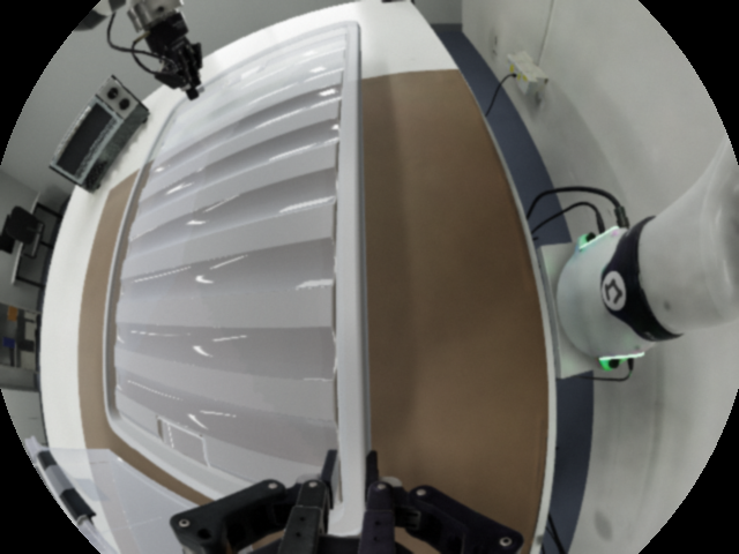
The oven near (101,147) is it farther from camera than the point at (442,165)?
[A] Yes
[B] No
[A] Yes
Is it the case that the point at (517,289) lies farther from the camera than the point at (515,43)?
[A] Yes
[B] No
[B] No
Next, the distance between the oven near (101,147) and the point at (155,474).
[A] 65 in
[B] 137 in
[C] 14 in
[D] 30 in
[D] 30 in
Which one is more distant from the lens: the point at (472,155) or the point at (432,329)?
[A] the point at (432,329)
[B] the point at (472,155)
[B] the point at (472,155)
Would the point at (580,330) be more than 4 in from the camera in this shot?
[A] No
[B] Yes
[B] Yes
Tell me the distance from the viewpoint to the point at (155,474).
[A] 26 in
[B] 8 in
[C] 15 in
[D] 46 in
[B] 8 in
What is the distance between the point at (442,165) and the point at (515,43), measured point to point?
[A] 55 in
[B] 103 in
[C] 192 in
[A] 55 in
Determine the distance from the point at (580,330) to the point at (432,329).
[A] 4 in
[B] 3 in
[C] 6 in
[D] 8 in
[D] 8 in
